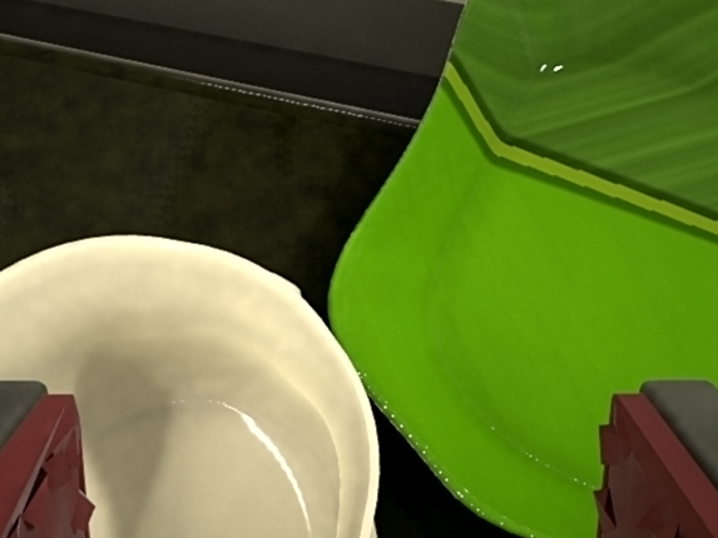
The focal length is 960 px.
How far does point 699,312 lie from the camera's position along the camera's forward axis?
19.2 cm

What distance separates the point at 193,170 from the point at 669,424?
0.528 ft

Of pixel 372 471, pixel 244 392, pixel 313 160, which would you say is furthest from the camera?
pixel 313 160

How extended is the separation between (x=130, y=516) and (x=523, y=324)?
84 mm

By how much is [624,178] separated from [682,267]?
2.3 centimetres

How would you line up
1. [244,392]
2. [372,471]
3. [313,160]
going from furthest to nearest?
[313,160], [244,392], [372,471]

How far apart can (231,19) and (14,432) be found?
227mm

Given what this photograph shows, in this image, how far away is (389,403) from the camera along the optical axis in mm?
162

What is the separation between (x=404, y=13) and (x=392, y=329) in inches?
4.27

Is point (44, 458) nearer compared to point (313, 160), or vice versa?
point (44, 458)

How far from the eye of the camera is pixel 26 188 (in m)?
0.208

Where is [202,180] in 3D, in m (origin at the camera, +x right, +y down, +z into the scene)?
(-0.034, -0.019, 0.209)

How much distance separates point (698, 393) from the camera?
67 millimetres

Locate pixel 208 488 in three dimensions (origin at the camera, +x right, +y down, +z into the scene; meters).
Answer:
(-0.028, 0.041, 0.173)

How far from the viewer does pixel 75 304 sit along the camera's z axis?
0.447ft

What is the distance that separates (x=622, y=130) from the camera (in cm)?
21.0

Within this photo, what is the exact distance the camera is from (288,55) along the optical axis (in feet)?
0.933

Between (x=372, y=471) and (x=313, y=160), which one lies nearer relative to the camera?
(x=372, y=471)

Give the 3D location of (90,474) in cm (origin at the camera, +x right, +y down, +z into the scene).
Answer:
(-5.0, 3.8, 17.3)

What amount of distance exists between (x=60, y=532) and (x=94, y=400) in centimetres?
11.3

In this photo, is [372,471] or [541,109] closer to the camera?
[372,471]

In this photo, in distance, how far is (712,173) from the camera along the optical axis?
0.206 m

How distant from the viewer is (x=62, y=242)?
20.2 cm
